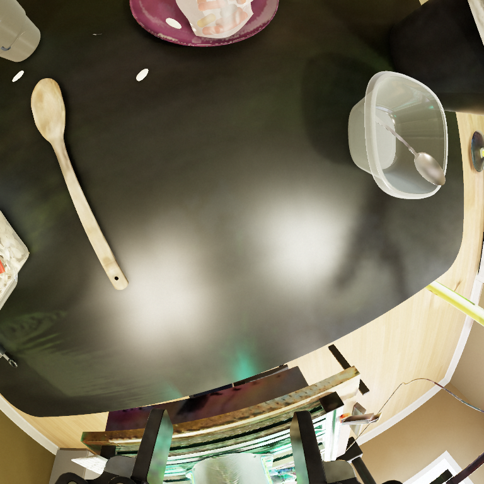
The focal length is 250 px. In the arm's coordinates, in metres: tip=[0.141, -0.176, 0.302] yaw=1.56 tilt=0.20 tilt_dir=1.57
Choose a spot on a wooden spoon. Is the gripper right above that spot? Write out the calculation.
Wooden spoon: pixel (45, 113)
Where the gripper would land: (201, 251)
Offset right in the picture ≈ -0.201 m
Offset up in the picture ≈ 0.199 m
Picture right, in the arm's axes = (cos(yaw), sin(yaw)) = (cos(1.56), sin(1.56)) = (0.011, 1.000)
Picture up, in the arm's axes = (-sin(yaw), cos(yaw)) = (-1.000, 0.011)
Move = offset right × picture right + offset up × picture up = -0.201 × (0.011, 1.000) + 0.199 × (-1.000, 0.011) = (-0.201, -0.199) m
New position = tip + move = (0.141, -0.176) + (-0.201, -0.199) = (-0.060, -0.375) m
Length of the move = √((-0.201)² + (-0.199)²) = 0.283 m
Lined up (within 0.02 m)? 0.283 ≥ 0.02, so no
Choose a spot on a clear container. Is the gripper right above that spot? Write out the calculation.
Clear container: pixel (11, 256)
Where the gripper would land: (201, 251)
Offset right in the picture ≈ -0.251 m
Offset up in the picture ≈ 0.026 m (as if seen from straight overhead; perspective puts the point's pixel below the landing spot)
Picture right, in the arm's axes = (cos(yaw), sin(yaw)) = (cos(1.56), sin(1.56)) = (0.011, 1.000)
Picture up, in the arm's axes = (-sin(yaw), cos(yaw)) = (-1.000, 0.011)
Move = offset right × picture right + offset up × picture up = -0.251 × (0.011, 1.000) + 0.026 × (-1.000, 0.011) = (-0.029, -0.251) m
New position = tip + move = (0.141, -0.176) + (-0.029, -0.251) = (0.112, -0.427) m
Length of the move = √((-0.029)² + (-0.251)²) = 0.253 m
Lined up (within 0.02 m)? 0.253 ≥ 0.02, so no
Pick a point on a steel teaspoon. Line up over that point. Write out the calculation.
Steel teaspoon: pixel (429, 169)
Where the gripper would land: (201, 251)
Offset right in the picture ≈ 0.313 m
Offset up in the picture ≈ 0.123 m
Picture right, in the arm's axes = (cos(yaw), sin(yaw)) = (cos(1.56), sin(1.56)) = (0.011, 1.000)
Picture up, in the arm's axes = (-sin(yaw), cos(yaw)) = (-1.000, 0.011)
Move = offset right × picture right + offset up × picture up = 0.313 × (0.011, 1.000) + 0.123 × (-1.000, 0.011) = (-0.120, 0.314) m
New position = tip + move = (0.141, -0.176) + (-0.120, 0.314) = (0.021, 0.138) m
Length of the move = √((-0.120)² + 0.314²) = 0.336 m
Lined up before moving (within 0.02 m)? 0.336 ≥ 0.02, so no
